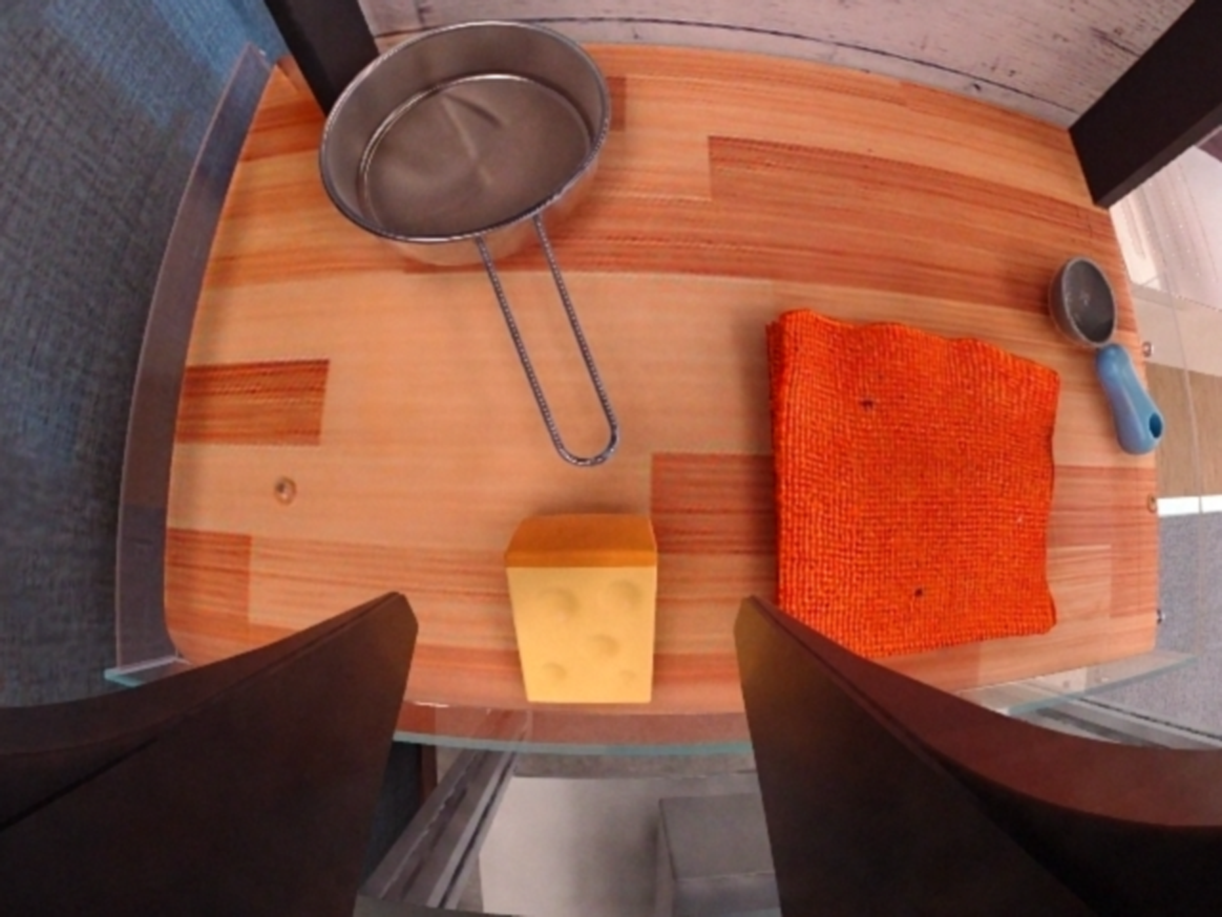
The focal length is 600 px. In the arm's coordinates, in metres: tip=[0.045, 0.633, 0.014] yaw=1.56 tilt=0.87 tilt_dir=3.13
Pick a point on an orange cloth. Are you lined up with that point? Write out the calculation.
Orange cloth: at (902, 562)
Going straight down, the gripper lands at: (582, 592)
Offset right in the picture ≈ 0.100 m
Offset up in the picture ≈ 0.004 m
Picture right, in the arm's axes = (cos(yaw), sin(yaw)) = (cos(1.56), sin(1.56)) = (0.011, 1.000)
Picture up, in the arm's axes = (-sin(yaw), cos(yaw)) = (-1.000, 0.011)
Move = offset right × picture right + offset up × picture up = 0.100 × (0.011, 1.000) + 0.004 × (-1.000, 0.011) = (-0.003, 0.100) m
New position = tip + move = (0.045, 0.633) + (-0.003, 0.100) = (0.042, 0.733) m
Length of the move = √((-0.003)² + 0.100²) = 0.100 m
Lined up (within 0.02 m)? 0.100 ≥ 0.02, so no
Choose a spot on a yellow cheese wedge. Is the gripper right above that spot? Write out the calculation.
Yellow cheese wedge: at (592, 568)
Going straight down, the gripper lands at: (582, 592)
Offset right in the picture ≈ 0.003 m
Offset up in the picture ≈ 0.007 m
Picture right, in the arm's axes = (cos(yaw), sin(yaw)) = (cos(1.56), sin(1.56)) = (0.011, 1.000)
Picture up, in the arm's axes = (-sin(yaw), cos(yaw)) = (-1.000, 0.011)
Move = offset right × picture right + offset up × picture up = 0.003 × (0.011, 1.000) + 0.007 × (-1.000, 0.011) = (-0.007, 0.003) m
New position = tip + move = (0.045, 0.633) + (-0.007, 0.003) = (0.038, 0.636) m
Length of the move = √((-0.007)² + 0.003²) = 0.008 m
Lined up (within 0.02 m)? 0.008 < 0.02, so yes
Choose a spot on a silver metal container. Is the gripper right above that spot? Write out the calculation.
Silver metal container: at (401, 146)
Going straight down, the gripper lands at: (582, 592)
Offset right in the picture ≈ -0.073 m
Offset up in the picture ≈ 0.159 m
Picture right, in the arm's axes = (cos(yaw), sin(yaw)) = (cos(1.56), sin(1.56)) = (0.011, 1.000)
Picture up, in the arm's axes = (-sin(yaw), cos(yaw)) = (-1.000, 0.011)
Move = offset right × picture right + offset up × picture up = -0.073 × (0.011, 1.000) + 0.159 × (-1.000, 0.011) = (-0.160, -0.071) m
New position = tip + move = (0.045, 0.633) + (-0.160, -0.071) = (-0.115, 0.562) m
Length of the move = √((-0.160)² + (-0.071)²) = 0.175 m
Lined up (within 0.02 m)? 0.175 ≥ 0.02, so no
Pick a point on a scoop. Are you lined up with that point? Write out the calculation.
Scoop: at (1074, 310)
Going straight down, the gripper lands at: (582, 592)
Offset right in the picture ≈ 0.198 m
Offset up in the picture ≈ 0.099 m
Picture right, in the arm's axes = (cos(yaw), sin(yaw)) = (cos(1.56), sin(1.56)) = (0.011, 1.000)
Picture up, in the arm's axes = (-sin(yaw), cos(yaw)) = (-1.000, 0.011)
Move = offset right × picture right + offset up × picture up = 0.198 × (0.011, 1.000) + 0.099 × (-1.000, 0.011) = (-0.097, 0.199) m
New position = tip + move = (0.045, 0.633) + (-0.097, 0.199) = (-0.052, 0.832) m
Length of the move = √((-0.097)² + 0.199²) = 0.221 m
Lined up (within 0.02 m)? 0.221 ≥ 0.02, so no
